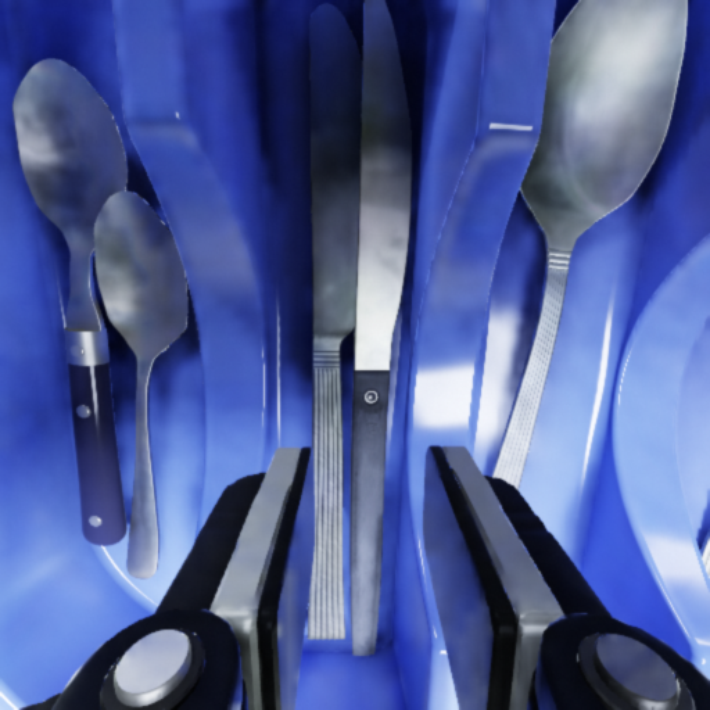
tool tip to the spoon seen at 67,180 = 12.4 cm
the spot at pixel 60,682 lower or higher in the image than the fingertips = Lower
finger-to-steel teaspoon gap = 9.6 cm
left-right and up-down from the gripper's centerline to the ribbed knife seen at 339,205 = Left by 0.8 cm, up by 6.1 cm
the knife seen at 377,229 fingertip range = 7.3 cm
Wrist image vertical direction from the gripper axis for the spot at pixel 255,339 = Up
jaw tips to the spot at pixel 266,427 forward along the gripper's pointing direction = 5.3 cm
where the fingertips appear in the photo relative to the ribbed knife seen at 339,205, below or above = Below
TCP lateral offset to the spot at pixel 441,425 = Right by 2.6 cm
